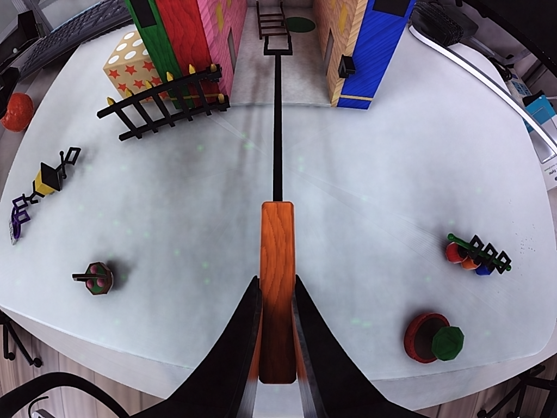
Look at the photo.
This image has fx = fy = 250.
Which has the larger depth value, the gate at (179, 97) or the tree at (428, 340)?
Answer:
Checking the gate at (179, 97) against the tree at (428, 340), the farther from the camera turns out to be the gate.
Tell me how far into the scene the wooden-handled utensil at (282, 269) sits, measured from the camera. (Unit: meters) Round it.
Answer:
The estimated depth of the wooden-handled utensil at (282, 269) from the camera is 0.09 m.
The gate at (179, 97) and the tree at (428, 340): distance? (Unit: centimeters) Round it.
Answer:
The distance of the gate at (179, 97) from the tree at (428, 340) is about 25 cm.
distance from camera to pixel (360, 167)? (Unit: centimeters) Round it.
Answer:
Along the camera's viewing axis, pixel (360, 167) is 18 cm out.
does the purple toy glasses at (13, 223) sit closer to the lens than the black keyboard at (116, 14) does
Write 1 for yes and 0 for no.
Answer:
1
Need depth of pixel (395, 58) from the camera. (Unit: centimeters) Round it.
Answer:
From the viewpoint of this photo, pixel (395, 58) is 23 cm away.
